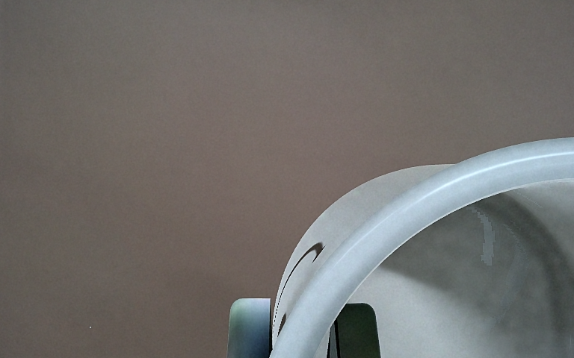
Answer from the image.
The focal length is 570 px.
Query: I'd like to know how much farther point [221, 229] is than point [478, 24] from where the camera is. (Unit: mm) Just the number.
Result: 122
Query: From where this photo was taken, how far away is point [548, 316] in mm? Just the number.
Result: 165
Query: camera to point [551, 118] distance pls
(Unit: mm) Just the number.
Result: 322
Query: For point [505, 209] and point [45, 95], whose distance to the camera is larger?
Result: point [45, 95]
